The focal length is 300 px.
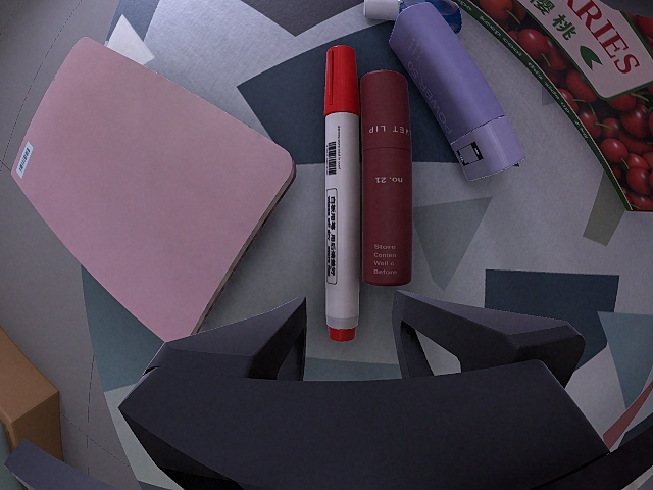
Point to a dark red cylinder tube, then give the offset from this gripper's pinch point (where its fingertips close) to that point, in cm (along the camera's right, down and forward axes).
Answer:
(386,260), offset (1.5, -1.9, 0.1)

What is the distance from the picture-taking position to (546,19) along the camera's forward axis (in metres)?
0.091

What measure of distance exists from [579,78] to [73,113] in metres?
0.278

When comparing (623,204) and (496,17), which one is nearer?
(496,17)

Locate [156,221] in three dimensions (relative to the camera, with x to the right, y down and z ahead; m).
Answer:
(-0.073, -0.010, 0.115)

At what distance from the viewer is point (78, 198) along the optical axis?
114 mm

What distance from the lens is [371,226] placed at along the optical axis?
0.123m

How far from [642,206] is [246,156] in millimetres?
250

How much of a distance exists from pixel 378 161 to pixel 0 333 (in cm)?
153.8

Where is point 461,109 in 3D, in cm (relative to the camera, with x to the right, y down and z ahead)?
(5.6, -5.6, 10.6)

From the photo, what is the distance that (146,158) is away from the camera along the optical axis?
113mm

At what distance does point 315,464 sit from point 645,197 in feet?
0.773

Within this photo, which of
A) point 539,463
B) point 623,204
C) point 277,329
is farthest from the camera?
point 623,204

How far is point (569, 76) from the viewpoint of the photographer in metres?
0.109

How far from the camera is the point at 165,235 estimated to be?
0.377 ft

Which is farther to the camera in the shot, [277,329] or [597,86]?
[597,86]

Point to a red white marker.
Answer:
(343, 287)

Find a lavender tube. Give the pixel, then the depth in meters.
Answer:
(456, 81), 0.102 meters

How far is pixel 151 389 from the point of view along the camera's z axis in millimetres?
36

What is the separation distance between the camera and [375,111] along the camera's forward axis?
11.8 cm
